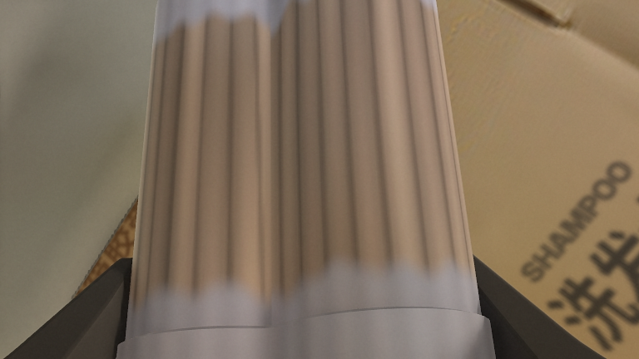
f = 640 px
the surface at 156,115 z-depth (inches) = 4.1
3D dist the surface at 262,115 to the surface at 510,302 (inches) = 1.8
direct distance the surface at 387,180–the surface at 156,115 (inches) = 1.6
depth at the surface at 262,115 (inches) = 3.9
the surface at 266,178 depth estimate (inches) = 3.8
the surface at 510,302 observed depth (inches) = 3.4
